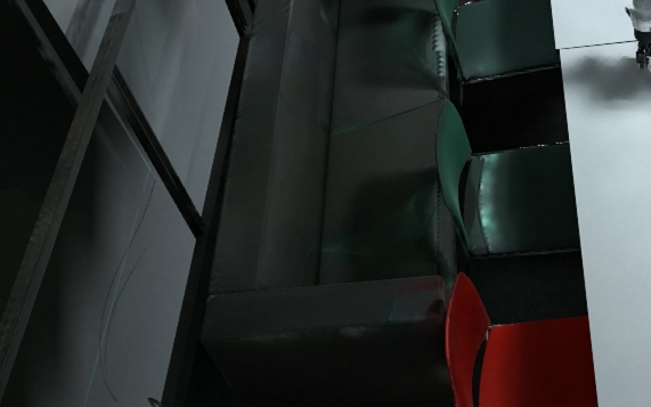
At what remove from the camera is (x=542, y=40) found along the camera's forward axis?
3582 millimetres

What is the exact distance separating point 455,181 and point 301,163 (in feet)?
2.074

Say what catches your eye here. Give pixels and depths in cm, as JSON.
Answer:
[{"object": "green chair", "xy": [495, 219], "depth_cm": 312.4}]

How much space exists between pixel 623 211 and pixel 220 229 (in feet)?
4.364

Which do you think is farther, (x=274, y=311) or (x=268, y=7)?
(x=268, y=7)

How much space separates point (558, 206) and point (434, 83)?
0.868m

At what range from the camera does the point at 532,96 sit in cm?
404.3

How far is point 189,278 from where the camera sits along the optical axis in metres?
3.715

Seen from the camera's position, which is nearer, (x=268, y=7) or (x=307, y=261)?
(x=307, y=261)

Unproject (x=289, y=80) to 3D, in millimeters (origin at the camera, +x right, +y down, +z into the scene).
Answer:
(-145, -489, 3558)

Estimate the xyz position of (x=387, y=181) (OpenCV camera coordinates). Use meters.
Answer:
(0.234, -0.082, 3.400)

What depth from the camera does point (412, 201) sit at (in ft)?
10.867

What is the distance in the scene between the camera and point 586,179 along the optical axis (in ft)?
9.065

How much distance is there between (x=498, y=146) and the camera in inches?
153.68

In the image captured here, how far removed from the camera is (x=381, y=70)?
3.804 m

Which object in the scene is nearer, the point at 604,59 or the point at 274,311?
the point at 274,311

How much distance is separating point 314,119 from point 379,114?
0.879 ft

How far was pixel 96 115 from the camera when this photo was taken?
2.970 meters
